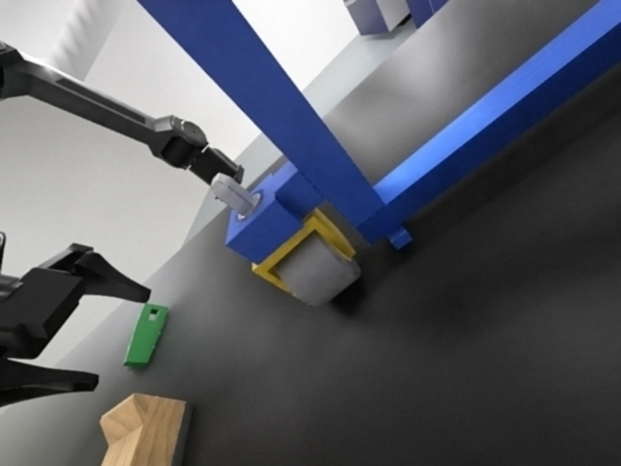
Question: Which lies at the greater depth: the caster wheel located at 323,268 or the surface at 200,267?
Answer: The surface at 200,267, by depth.

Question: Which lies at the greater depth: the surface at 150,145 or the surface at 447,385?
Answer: The surface at 150,145, by depth.

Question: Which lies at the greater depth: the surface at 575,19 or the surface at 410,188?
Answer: The surface at 575,19, by depth.

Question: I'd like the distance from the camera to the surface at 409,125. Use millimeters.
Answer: 162 mm or so.

